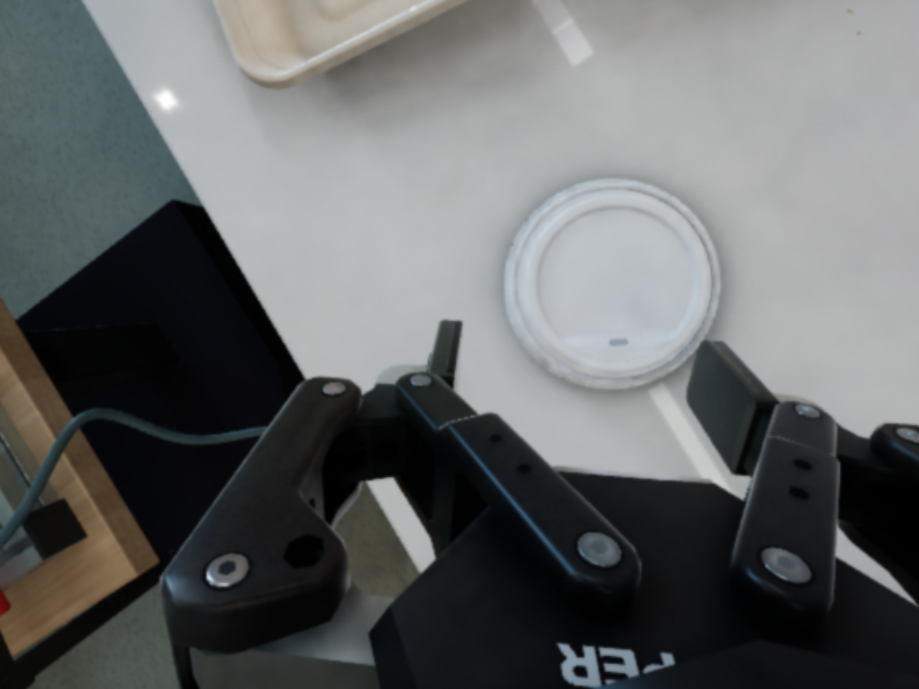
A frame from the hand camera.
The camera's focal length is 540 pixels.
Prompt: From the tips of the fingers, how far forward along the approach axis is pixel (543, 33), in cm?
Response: Estimated 11 centimeters.

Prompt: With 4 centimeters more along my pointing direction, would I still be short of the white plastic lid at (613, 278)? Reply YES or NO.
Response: YES

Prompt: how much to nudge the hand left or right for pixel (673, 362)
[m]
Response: Close to 0.05 meters to the right.

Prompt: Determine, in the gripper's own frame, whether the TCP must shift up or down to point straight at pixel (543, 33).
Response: Move up.

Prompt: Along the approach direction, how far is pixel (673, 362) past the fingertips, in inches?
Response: It's 2 inches.

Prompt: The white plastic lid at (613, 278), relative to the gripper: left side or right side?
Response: From what I can see, right.

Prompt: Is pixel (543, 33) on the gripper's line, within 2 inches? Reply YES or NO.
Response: NO

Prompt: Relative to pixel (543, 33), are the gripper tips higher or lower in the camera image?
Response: The gripper tips are lower in the camera image.

